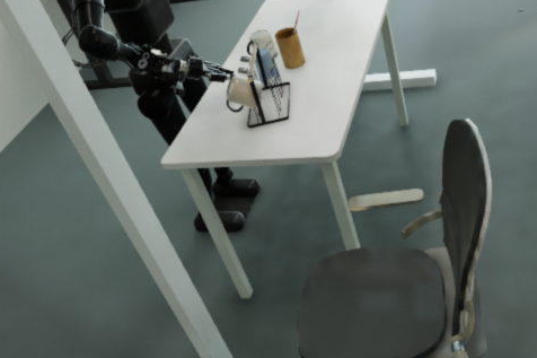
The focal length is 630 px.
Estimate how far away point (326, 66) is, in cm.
230.8
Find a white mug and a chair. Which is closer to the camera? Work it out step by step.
White mug: pixel (239, 85), depth ≈ 199.8 cm
Chair: pixel (416, 320), depth ≈ 168.6 cm
Depths: 168.6 < 199.8
Closer to the camera: chair
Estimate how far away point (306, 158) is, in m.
1.893
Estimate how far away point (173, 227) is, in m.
2.923
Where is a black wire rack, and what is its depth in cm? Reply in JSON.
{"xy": [265, 81], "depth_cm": 224.5}
